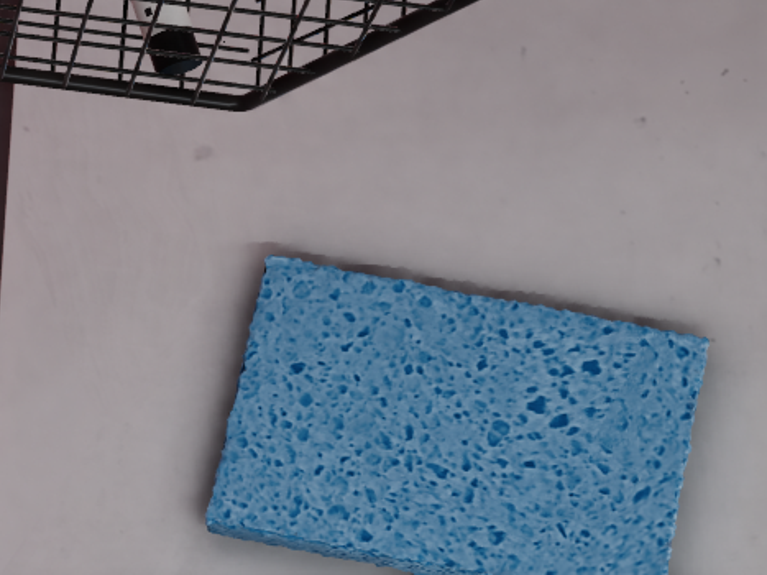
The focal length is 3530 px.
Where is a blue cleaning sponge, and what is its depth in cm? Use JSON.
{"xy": [606, 408], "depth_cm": 92.0}
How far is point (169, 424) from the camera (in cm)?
93.5
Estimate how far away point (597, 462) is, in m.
0.92
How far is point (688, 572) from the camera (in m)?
0.92
